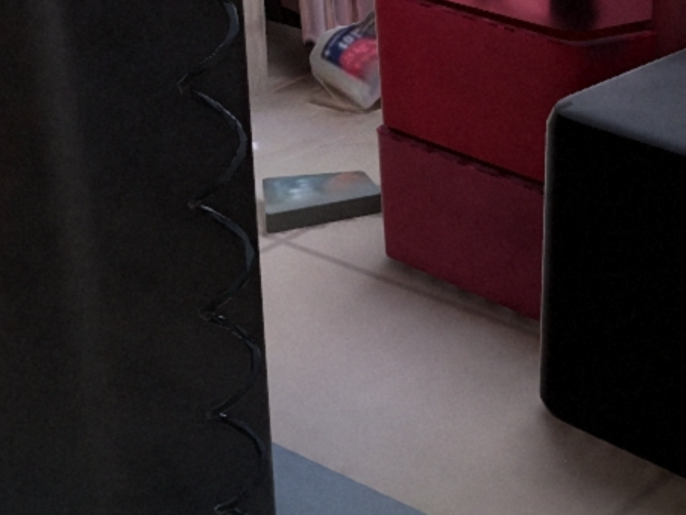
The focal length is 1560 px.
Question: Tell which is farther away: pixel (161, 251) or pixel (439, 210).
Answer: pixel (439, 210)

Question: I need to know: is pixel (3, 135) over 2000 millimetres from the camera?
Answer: no

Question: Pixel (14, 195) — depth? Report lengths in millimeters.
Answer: 960

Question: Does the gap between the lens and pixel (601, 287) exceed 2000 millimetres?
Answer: no

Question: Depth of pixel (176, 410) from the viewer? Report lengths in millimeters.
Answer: 1044

